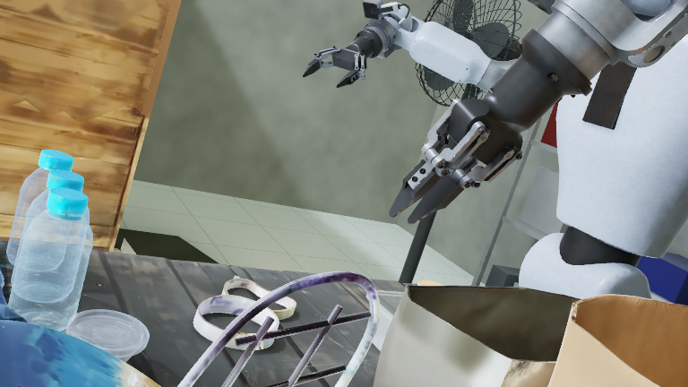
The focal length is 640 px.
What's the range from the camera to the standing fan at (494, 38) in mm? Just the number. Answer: 1785
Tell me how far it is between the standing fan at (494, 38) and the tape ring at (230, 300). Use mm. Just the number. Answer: 1331
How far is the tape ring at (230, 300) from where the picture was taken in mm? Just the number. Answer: 701
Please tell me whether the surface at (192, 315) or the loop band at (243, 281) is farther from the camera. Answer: loop band at (243, 281)
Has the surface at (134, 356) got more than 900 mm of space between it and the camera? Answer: no
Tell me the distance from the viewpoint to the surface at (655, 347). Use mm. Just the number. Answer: 543
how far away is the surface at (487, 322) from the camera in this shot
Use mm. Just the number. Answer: 685
